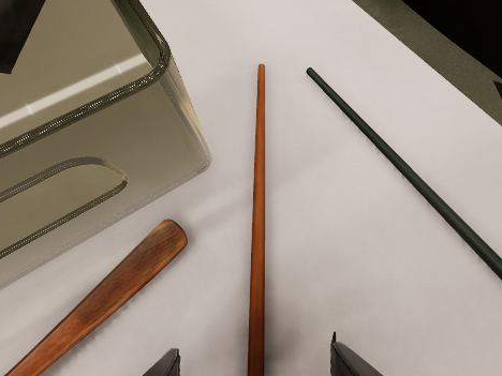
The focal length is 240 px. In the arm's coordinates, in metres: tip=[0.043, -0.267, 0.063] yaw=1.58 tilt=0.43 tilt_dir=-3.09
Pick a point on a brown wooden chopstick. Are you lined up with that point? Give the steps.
Brown wooden chopstick: pixel (254, 367)
Going straight down, the gripper lands at: (255, 340)
Error right in the picture ≈ -0.001 m
Error up in the picture ≈ -0.009 m
Picture right, in the arm's axes = (cos(yaw), sin(yaw)) = (cos(1.58), sin(1.58)) = (-0.009, 1.000)
Picture up, in the arm's axes = (-sin(yaw), cos(yaw)) = (-1.000, -0.009)
Move = error right · picture right + error up · picture up = -0.001 · (-0.009, 1.000) + (-0.009) · (-1.000, -0.009) = (0.009, -0.001) m
Goal = tip + move = (0.043, -0.267) + (0.009, -0.001) = (0.052, -0.268) m
Length of the move = √(0.009² + (-0.001)²) = 0.009 m
Lined up (within 0.02 m)? 0.009 < 0.02, so yes
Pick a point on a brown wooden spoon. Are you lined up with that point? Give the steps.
Brown wooden spoon: pixel (114, 286)
Going straight down, the gripper lands at: (255, 340)
Error right in the picture ≈ -0.064 m
Error up in the picture ≈ 0.020 m
Picture right, in the arm's axes = (cos(yaw), sin(yaw)) = (cos(1.58), sin(1.58)) = (-0.009, 1.000)
Picture up, in the arm's axes = (-sin(yaw), cos(yaw)) = (-1.000, -0.009)
Move = error right · picture right + error up · picture up = -0.064 · (-0.009, 1.000) + 0.020 · (-1.000, -0.009) = (-0.019, -0.064) m
Goal = tip + move = (0.043, -0.267) + (-0.019, -0.064) = (0.024, -0.331) m
Length of the move = √((-0.019)² + (-0.064)²) = 0.067 m
Lined up (within 0.02 m)? 0.067 ≥ 0.02, so no
